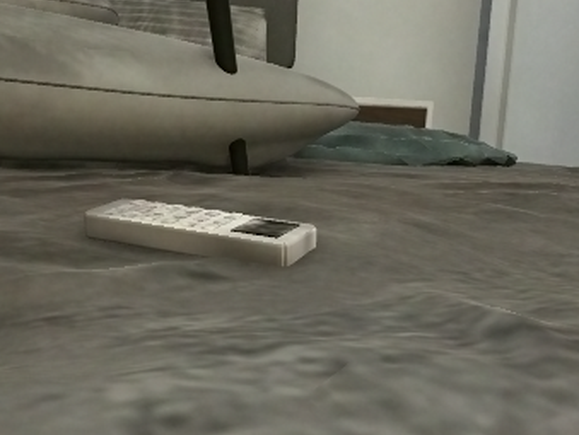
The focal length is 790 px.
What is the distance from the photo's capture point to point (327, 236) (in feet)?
1.577

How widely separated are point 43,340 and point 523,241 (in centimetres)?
34.0

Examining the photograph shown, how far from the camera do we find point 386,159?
105.5 centimetres

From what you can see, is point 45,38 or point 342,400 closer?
point 342,400

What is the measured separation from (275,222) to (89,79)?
0.370m

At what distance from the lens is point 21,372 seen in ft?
0.832

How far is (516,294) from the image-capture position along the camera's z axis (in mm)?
403

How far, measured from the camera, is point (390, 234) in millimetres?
493

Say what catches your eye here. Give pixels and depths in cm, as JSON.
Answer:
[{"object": "white remote", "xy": [253, 241], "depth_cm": 42.5}]

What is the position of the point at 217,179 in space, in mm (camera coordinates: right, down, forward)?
(-66, -34, 714)

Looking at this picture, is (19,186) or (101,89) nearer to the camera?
(19,186)

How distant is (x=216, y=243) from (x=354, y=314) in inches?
4.59

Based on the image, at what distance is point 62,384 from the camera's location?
0.233 meters

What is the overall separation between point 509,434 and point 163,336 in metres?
0.136

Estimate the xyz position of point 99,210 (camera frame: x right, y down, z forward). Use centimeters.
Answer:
(-11.7, -0.4, 47.9)

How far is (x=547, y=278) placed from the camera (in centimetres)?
45.5

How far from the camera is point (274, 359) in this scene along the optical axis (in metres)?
0.268

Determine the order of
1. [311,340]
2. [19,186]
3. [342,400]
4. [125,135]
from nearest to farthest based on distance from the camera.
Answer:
[342,400], [311,340], [19,186], [125,135]
